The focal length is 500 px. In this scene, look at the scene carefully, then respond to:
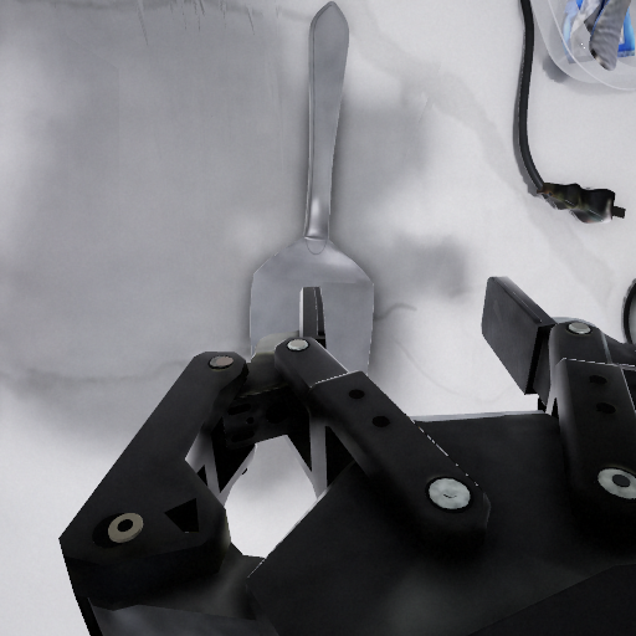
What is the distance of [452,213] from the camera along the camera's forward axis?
0.988 ft

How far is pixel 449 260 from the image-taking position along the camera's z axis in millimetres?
303

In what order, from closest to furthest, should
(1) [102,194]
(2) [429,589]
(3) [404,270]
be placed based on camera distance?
(2) [429,589]
(1) [102,194]
(3) [404,270]

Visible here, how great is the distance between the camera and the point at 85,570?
7.1cm

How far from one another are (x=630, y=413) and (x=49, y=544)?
29.4cm

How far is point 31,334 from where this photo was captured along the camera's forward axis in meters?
0.266

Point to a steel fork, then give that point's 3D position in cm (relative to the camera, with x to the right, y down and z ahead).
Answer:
(601, 36), at (14.7, -14.5, 26.1)

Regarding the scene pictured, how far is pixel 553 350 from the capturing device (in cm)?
11.6

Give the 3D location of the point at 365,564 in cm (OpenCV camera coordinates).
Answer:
(0.7, 3.5, 7.1)

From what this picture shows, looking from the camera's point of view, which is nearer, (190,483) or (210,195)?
(190,483)

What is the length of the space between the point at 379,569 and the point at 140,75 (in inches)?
10.82

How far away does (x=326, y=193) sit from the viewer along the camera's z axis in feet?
0.914

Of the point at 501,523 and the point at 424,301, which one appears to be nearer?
the point at 501,523

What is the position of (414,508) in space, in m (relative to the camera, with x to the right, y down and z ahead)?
(0.014, 0.027, 0.072)

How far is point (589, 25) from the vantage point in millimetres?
290

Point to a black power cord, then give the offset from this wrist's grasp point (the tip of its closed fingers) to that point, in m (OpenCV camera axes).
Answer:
[598,200], offset (0.137, -0.064, 0.126)

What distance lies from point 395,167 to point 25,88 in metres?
0.200

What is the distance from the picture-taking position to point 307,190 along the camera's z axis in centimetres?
28.5

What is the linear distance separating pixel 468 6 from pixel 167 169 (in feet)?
0.652
